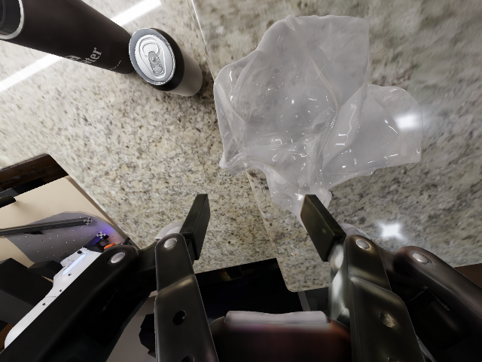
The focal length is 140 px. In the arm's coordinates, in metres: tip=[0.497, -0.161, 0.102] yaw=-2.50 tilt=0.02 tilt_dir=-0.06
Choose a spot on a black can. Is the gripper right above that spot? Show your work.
Black can: pixel (169, 64)
Spot straight below the gripper: (250, 165)
Error right in the image: about -0.101 m
Error up in the image: about 0.113 m
Image right, in the arm's axes = (cos(yaw), sin(yaw)) = (cos(-2.50), sin(-2.50)) = (-0.801, -0.598)
Image up, in the arm's axes = (-sin(yaw), cos(yaw)) = (0.598, -0.801)
Move = error right * image right + error up * image up = -0.101 * (-0.801, -0.598) + 0.113 * (0.598, -0.801) = (0.148, -0.030) m
Goal = tip + move = (0.497, -0.161) + (0.148, -0.030) = (0.645, -0.191) m
Distance to move = sqrt(0.148^2 + (-0.030)^2) = 0.151 m
Lined up (within 0.02 m)? 0.151 >= 0.02, so no
